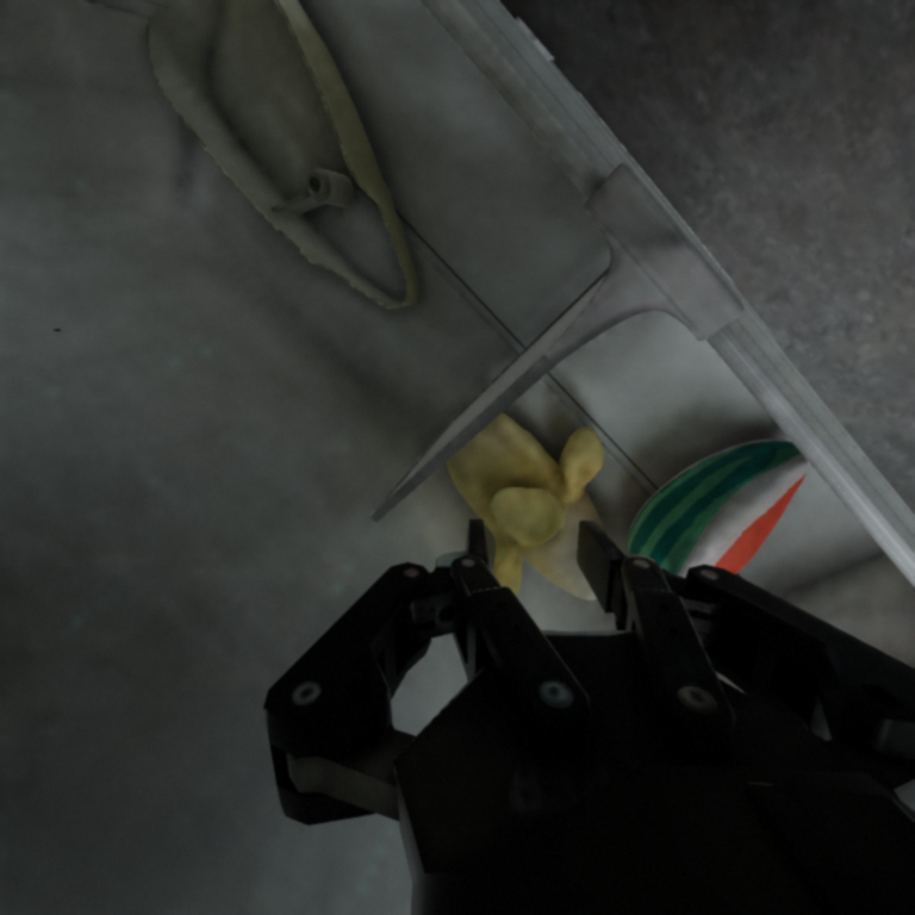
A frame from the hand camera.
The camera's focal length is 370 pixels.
**Question:** How far forward of the tool tip is the hollow pointed oval shell at pixel (231, 55), along the tool axis? Answer in centimetres. Use a full sentence.
**Answer:** Moving straight along its axis, the tool tip reaches the level of the hollow pointed oval shell at pixel (231, 55) after 5 cm.

**Question:** Which side of the fingers is the hollow pointed oval shell at pixel (231, 55) on, and how far over? Answer in centimetres. Use a full sentence.
**Answer:** Centering the tool tip on the hollow pointed oval shell at pixel (231, 55) calls for a sideways translation of 14 cm left.

**Question:** How far do I need to slide sideways to line up with the spot at (285, 188)? Answer in centimetres. Use a full sentence.
**Answer:** To line the gripper up with the spot at (285, 188), it needs to move 12 cm left.

**Question:** lateral offset of the spot at (566, 616) from the gripper fingers? Answer in centimetres. Use a full sentence.
**Answer:** The lateral move that lines the hand up with the spot at (566, 616) is 4 cm right.

**Question:** What distance lies between the spot at (623, 521) and the tips of the gripper? Answer in centimetres. Tell me briefly.
**Answer:** Distance from the fingertips to the spot at (623, 521): 9 cm.

**Question:** Vertically, in the tool's frame, how far is it from the tool tip's line to the hollow pointed oval shell at pixel (231, 55)? Answer in centimetres. Use a full sentence.
**Answer:** In tool coordinates, the vertical delta from the gripper's pointing axis to the hollow pointed oval shell at pixel (231, 55) is 21 cm up.

